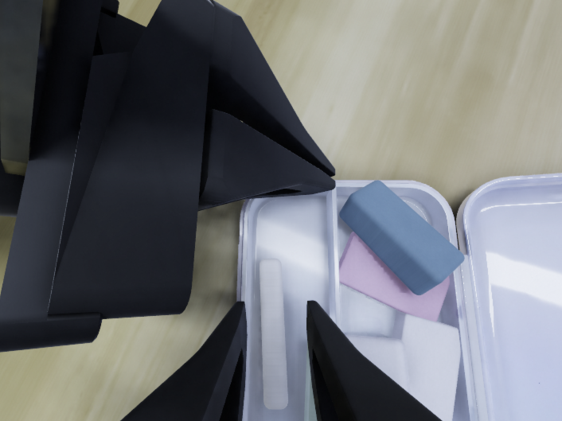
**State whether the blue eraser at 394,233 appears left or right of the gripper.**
right

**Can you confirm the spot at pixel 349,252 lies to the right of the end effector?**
Yep

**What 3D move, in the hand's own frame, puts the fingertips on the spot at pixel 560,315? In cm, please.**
right: 11.2, then down: 1.0, then forward: 1.5

